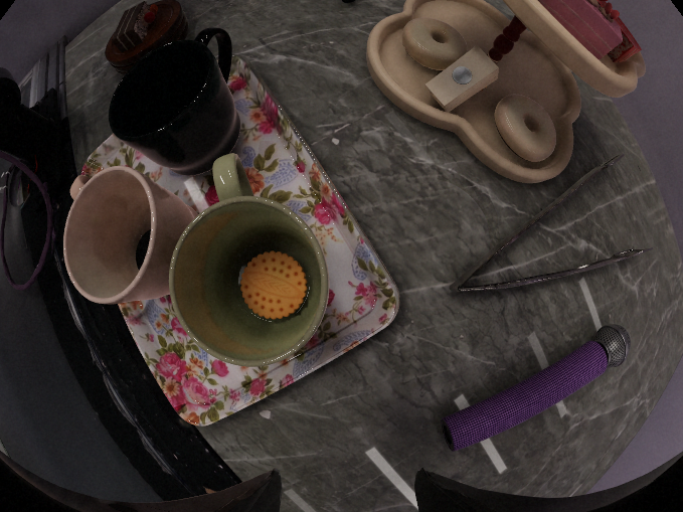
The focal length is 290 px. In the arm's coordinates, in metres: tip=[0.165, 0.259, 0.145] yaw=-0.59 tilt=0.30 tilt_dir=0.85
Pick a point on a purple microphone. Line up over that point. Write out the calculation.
Purple microphone: at (475, 416)
Going straight down, the gripper lands at: (339, 364)
Offset right in the image ≈ 0.112 m
Offset up in the image ≈ -0.047 m
Image right, in the arm's axes = (cos(yaw), sin(yaw)) = (cos(-0.59), sin(-0.59)) = (0.831, -0.556)
Image up, in the arm's axes = (-sin(yaw), cos(yaw)) = (0.556, 0.831)
Move = offset right · image right + offset up · image up = 0.112 · (0.831, -0.556) + (-0.047) · (0.556, 0.831) = (0.067, -0.101) m
New position = tip + move = (0.165, 0.259) + (0.067, -0.101) = (0.232, 0.158) m
Length of the move = √(0.067² + (-0.101)²) = 0.121 m
Lined up already (within 0.02 m)? 0.121 ≥ 0.02, so no
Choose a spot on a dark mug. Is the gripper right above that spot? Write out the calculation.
Dark mug: at (173, 129)
Going straight down, the gripper lands at: (339, 364)
Offset right in the image ≈ -0.107 m
Offset up in the image ≈ 0.161 m
Image right, in the arm's axes = (cos(yaw), sin(yaw)) = (cos(-0.59), sin(-0.59)) = (0.831, -0.556)
Image up, in the arm's axes = (-sin(yaw), cos(yaw)) = (0.556, 0.831)
Move = offset right · image right + offset up · image up = -0.107 · (0.831, -0.556) + 0.161 · (0.556, 0.831) = (0.001, 0.193) m
New position = tip + move = (0.165, 0.259) + (0.001, 0.193) = (0.166, 0.452) m
Length of the move = √(0.001² + 0.193²) = 0.193 m
Lined up (within 0.02 m)? 0.193 ≥ 0.02, so no
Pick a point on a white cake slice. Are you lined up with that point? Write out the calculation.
White cake slice: at (480, 68)
Going straight down, the gripper lands at: (339, 364)
Offset right in the image ≈ 0.118 m
Offset up in the image ≈ 0.244 m
Image right, in the arm's axes = (cos(yaw), sin(yaw)) = (cos(-0.59), sin(-0.59)) = (0.831, -0.556)
Image up, in the arm's axes = (-sin(yaw), cos(yaw)) = (0.556, 0.831)
Move = offset right · image right + offset up · image up = 0.118 · (0.831, -0.556) + 0.244 · (0.556, 0.831) = (0.234, 0.137) m
New position = tip + move = (0.165, 0.259) + (0.234, 0.137) = (0.399, 0.396) m
Length of the move = √(0.234² + 0.137²) = 0.271 m
Lined up (within 0.02 m)? 0.271 ≥ 0.02, so no
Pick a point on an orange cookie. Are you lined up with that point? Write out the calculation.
Orange cookie: at (284, 286)
Going straight down, the gripper lands at: (339, 364)
Offset right in the image ≈ -0.041 m
Offset up in the image ≈ 0.064 m
Image right, in the arm's axes = (cos(yaw), sin(yaw)) = (cos(-0.59), sin(-0.59)) = (0.831, -0.556)
Image up, in the arm's axes = (-sin(yaw), cos(yaw)) = (0.556, 0.831)
Move = offset right · image right + offset up · image up = -0.041 · (0.831, -0.556) + 0.064 · (0.556, 0.831) = (0.002, 0.076) m
New position = tip + move = (0.165, 0.259) + (0.002, 0.076) = (0.167, 0.335) m
Length of the move = √(0.002² + 0.076²) = 0.076 m
Lined up (within 0.02 m)? 0.076 ≥ 0.02, so no
